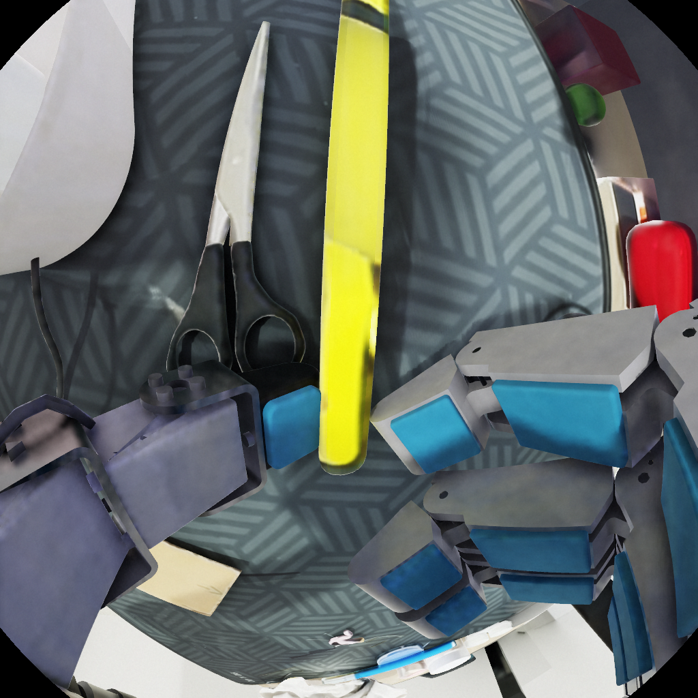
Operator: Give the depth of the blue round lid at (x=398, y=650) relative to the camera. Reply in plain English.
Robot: 208 mm from the camera.
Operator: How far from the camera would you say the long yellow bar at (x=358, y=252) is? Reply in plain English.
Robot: Close to 75 mm.
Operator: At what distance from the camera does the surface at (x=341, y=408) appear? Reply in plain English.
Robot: About 86 mm from the camera.
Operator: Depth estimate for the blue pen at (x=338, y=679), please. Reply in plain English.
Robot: It's 196 mm away.
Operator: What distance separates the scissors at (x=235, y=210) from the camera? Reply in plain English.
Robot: 91 mm or so.
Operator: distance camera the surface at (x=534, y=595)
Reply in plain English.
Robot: I'd estimate 65 mm.
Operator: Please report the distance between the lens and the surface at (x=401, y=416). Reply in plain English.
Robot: Roughly 82 mm.
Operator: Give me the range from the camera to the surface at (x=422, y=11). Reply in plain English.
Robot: The camera is 82 mm from the surface at (x=422, y=11).
